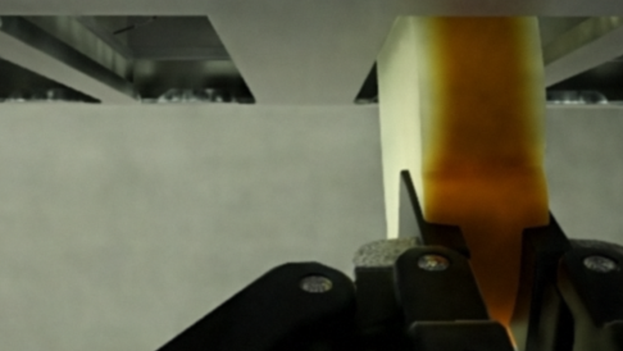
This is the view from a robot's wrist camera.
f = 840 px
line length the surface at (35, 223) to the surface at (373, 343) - 28.5 cm
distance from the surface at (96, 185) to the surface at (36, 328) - 6.9 cm
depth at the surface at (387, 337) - 12.4 cm
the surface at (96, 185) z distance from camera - 37.5 cm
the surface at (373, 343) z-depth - 12.4 cm
